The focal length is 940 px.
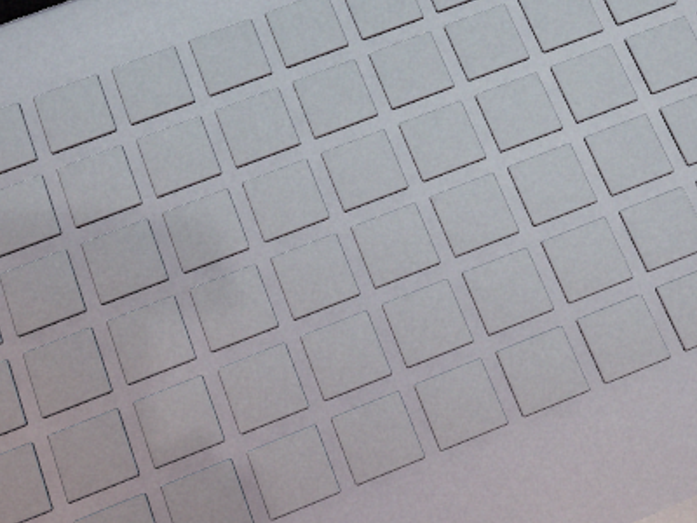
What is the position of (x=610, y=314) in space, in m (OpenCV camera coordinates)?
(0.065, 0.013, 0.229)

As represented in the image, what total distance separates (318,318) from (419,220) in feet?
0.116

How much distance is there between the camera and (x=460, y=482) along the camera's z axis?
8.76 inches

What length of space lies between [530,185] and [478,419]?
0.199ft

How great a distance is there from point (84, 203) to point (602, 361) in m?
0.136

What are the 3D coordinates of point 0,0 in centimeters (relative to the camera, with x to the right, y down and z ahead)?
(-9.3, -7.0, 25.9)

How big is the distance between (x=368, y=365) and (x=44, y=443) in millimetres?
80

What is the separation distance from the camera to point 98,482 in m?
0.227

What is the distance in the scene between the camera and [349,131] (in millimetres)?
246

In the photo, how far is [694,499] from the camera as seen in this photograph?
218 mm

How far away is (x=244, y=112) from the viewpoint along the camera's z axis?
0.815 ft

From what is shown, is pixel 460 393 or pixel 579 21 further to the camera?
pixel 579 21

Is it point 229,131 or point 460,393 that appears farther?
point 229,131

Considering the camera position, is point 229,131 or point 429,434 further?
point 229,131

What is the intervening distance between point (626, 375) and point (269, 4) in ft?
0.444

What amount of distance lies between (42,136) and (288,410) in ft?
0.319

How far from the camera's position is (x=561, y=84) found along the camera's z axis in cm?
24.5

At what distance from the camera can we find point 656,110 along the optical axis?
24.2 centimetres

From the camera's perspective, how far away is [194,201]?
243mm

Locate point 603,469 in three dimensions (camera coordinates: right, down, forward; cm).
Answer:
(6.1, 5.0, 22.1)

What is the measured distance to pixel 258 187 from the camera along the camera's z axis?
0.243 m
